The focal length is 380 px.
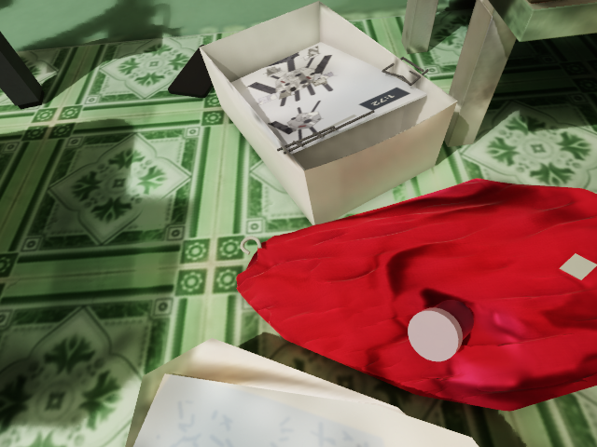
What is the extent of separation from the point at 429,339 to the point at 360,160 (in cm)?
20.8

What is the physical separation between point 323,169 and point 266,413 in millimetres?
251

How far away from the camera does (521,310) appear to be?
39.0cm

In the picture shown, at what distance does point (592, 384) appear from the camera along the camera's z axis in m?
0.35

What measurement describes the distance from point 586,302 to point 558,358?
0.07 meters

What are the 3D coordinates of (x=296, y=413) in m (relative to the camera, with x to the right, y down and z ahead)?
(-0.002, 0.155, 0.309)

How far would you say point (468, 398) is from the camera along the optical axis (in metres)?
0.36

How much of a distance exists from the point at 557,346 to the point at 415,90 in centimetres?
33.9

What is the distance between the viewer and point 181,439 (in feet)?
1.01

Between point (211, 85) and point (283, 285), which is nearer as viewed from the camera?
point (283, 285)

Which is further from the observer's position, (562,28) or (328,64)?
(328,64)

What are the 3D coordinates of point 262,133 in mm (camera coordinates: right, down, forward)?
(-47, -118, 498)

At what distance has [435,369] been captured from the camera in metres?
0.38

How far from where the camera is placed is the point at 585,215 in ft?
1.48

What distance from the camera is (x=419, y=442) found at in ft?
0.92

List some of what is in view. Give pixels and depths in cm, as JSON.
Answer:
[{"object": "jar", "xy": [435, 323], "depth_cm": 34.1}, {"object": "white cardboard box", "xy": [387, 169], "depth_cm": 48.5}]

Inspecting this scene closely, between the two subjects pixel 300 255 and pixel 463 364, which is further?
pixel 300 255

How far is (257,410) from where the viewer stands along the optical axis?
0.32 m
